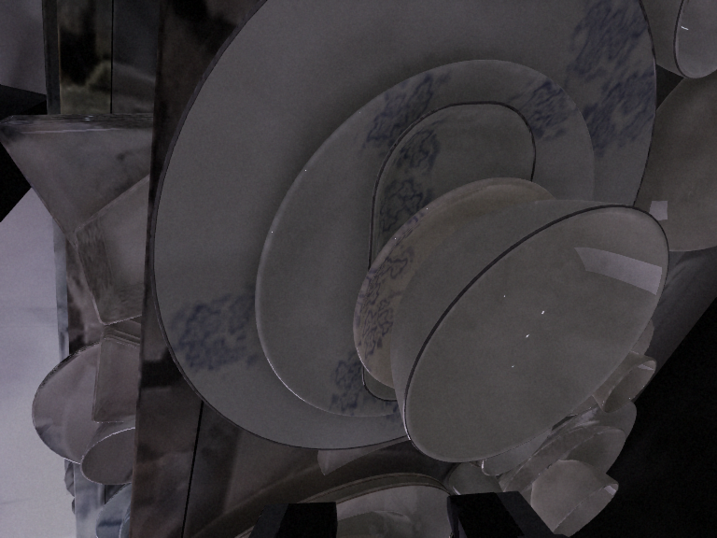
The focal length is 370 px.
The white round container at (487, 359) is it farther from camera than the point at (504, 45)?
Yes

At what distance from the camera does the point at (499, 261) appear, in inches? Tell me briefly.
The point at (499, 261) sits 4.1 in from the camera.

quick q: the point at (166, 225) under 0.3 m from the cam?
Yes

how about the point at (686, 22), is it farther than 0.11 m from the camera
Yes

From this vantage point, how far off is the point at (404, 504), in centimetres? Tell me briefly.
The point at (404, 504) has a depth from the camera of 30.1 cm.

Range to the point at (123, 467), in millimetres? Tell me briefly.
Measured from the camera, the point at (123, 467) is 511 mm away.

